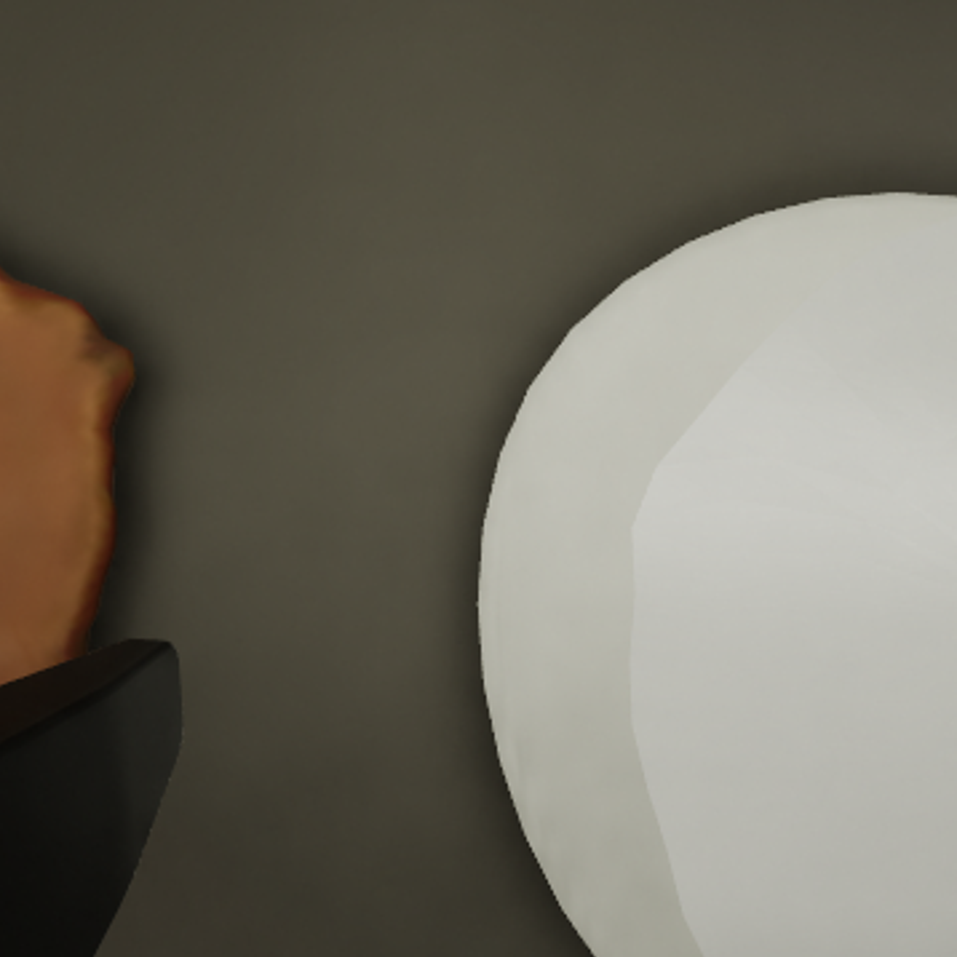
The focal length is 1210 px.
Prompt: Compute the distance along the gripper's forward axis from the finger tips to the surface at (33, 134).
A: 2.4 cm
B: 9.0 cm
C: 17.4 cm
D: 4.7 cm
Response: B

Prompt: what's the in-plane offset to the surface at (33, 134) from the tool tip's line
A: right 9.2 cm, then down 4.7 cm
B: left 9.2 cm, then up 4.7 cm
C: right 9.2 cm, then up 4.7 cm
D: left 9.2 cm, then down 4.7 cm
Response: B

